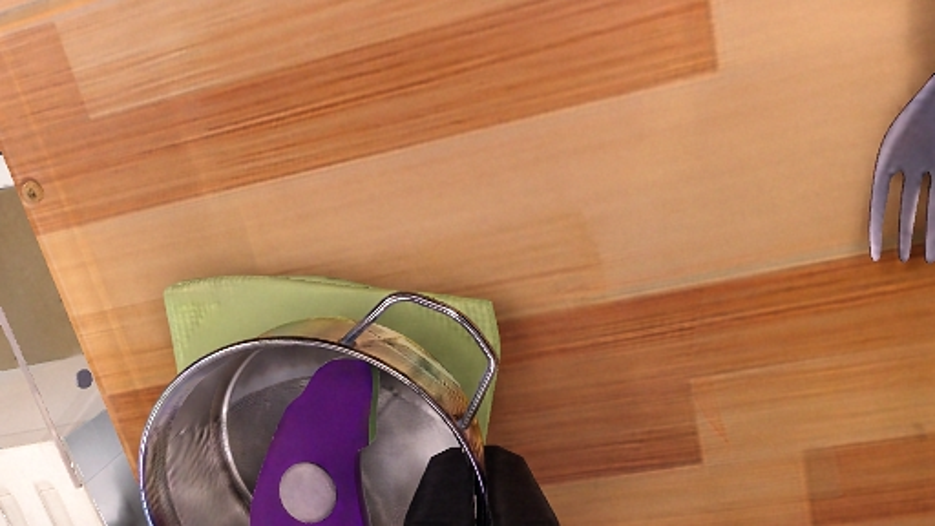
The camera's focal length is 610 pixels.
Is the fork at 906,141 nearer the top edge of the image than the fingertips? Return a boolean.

True

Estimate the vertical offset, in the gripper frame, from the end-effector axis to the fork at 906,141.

91 mm up

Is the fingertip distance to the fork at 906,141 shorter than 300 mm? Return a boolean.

True

